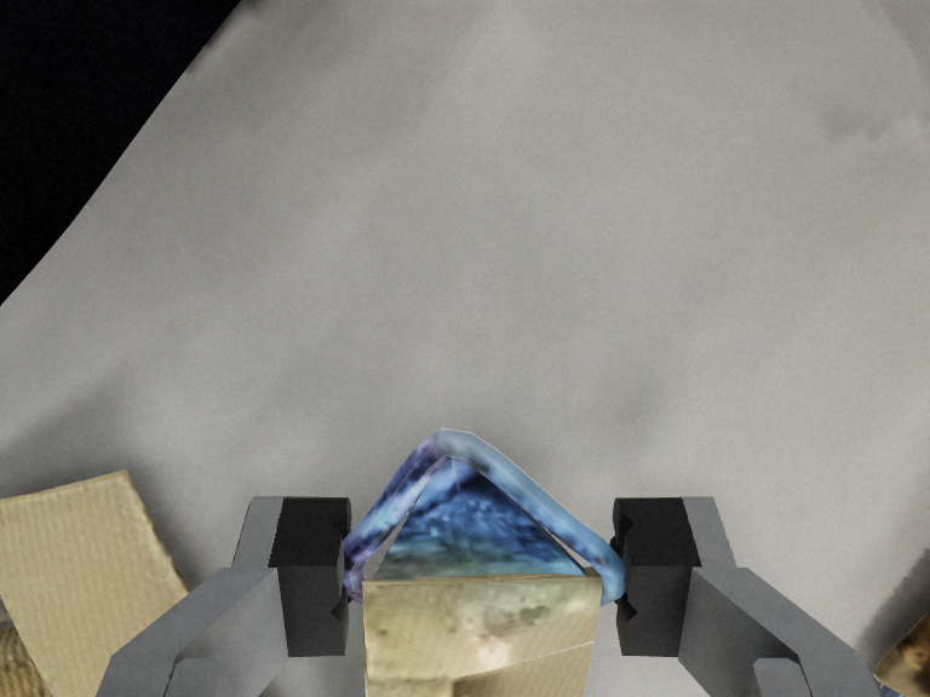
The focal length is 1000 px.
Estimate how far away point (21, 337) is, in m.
0.168
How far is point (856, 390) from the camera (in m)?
0.162
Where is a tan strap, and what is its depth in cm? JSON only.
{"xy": [425, 622], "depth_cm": 14.6}
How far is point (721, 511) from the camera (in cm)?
17.2
